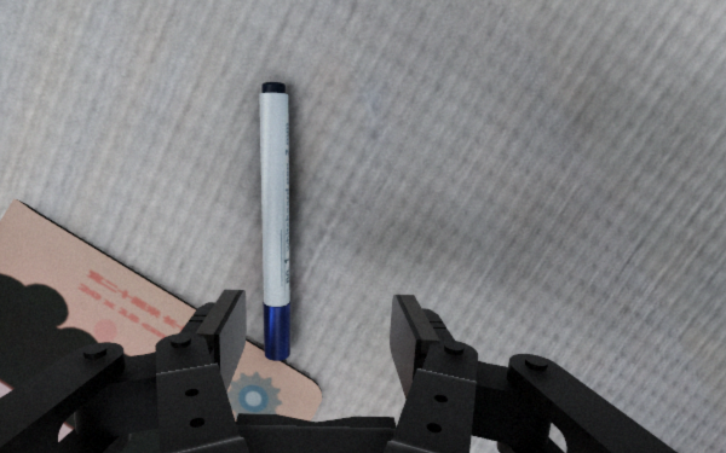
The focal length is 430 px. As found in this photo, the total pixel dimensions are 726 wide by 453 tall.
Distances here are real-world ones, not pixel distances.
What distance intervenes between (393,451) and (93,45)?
22.5 cm

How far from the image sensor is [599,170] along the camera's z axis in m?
0.24

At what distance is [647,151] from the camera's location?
24.1 cm

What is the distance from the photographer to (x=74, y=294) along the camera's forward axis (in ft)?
0.72

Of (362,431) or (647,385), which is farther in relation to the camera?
(647,385)

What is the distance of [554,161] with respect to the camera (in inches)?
9.34

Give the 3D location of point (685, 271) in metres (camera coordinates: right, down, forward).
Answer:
(0.180, 0.026, 0.258)

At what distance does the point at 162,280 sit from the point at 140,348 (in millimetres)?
41

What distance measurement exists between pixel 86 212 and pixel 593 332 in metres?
0.29

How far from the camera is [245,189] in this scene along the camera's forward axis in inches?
8.72

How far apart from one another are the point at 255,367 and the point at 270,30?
17.8 cm

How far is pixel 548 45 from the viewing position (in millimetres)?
224

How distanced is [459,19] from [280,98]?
9.5 cm

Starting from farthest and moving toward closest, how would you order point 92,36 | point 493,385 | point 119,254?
1. point 119,254
2. point 92,36
3. point 493,385

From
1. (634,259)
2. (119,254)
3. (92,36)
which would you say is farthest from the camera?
(634,259)

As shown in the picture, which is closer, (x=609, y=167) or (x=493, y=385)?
(x=493, y=385)

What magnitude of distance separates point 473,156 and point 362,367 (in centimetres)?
13.4

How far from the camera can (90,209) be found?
215mm

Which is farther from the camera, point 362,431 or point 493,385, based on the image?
point 493,385

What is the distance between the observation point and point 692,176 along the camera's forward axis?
246mm

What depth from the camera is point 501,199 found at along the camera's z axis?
0.24 metres

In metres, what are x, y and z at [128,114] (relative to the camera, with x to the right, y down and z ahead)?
(-0.117, -0.056, 0.207)

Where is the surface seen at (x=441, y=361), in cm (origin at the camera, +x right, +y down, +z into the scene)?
(1.8, 3.3, 10.5)
